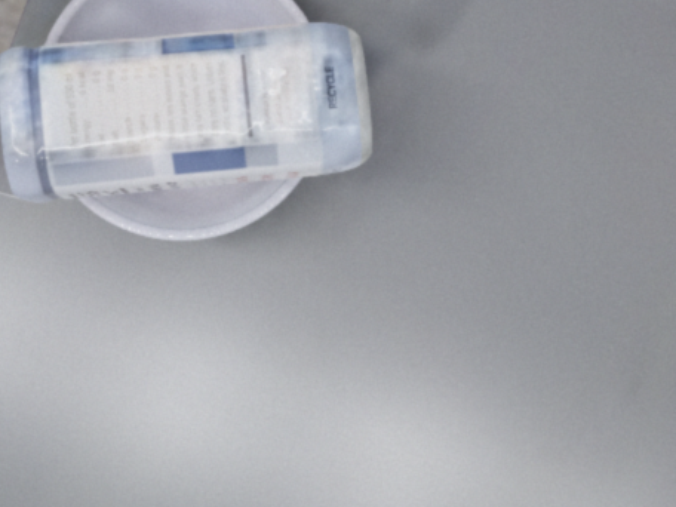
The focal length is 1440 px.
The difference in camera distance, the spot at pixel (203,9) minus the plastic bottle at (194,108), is 10.4 centimetres.
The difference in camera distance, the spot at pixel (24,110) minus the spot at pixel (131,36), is -10.9 centimetres.
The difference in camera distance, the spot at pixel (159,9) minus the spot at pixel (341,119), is 9.9 centimetres.
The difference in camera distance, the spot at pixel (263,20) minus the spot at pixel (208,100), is 9.3 centimetres.
